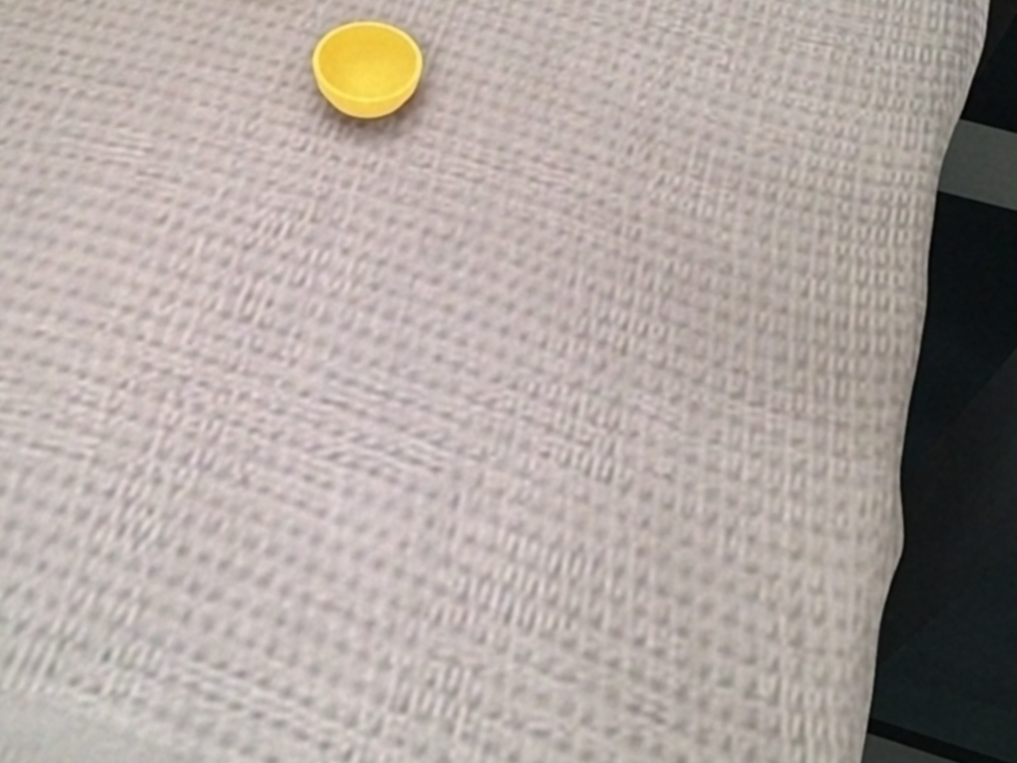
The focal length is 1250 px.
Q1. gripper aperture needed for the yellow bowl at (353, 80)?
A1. 48 mm.

